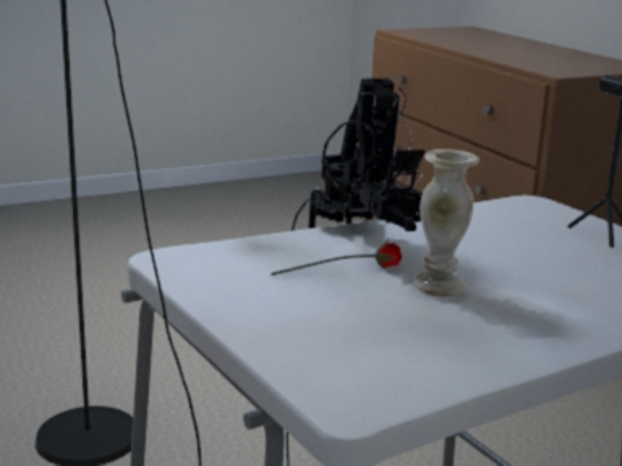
Estimate depth: the marble vase at [439, 230].
Options: 198 centimeters | 54 centimeters | 128 centimeters | 83 centimeters
128 centimeters
Let me know the depth of the red rose at [384, 259].
Options: 68 centimeters | 140 centimeters
140 centimeters
what is distance of the surface at [530, 133] to the camera
Options: 148 centimeters | 269 centimeters | 487 centimeters | 82 centimeters
269 centimeters
